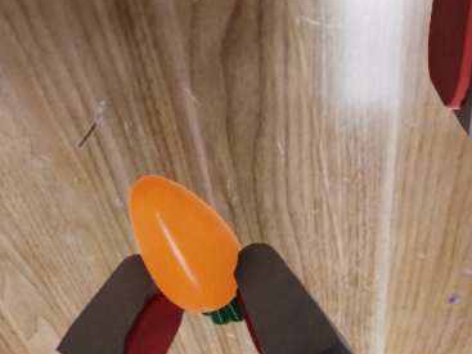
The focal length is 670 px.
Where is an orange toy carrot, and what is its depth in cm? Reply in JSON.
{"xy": [205, 272], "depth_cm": 24.6}
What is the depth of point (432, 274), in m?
0.449
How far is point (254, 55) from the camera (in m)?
0.333
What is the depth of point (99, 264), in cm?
46.0
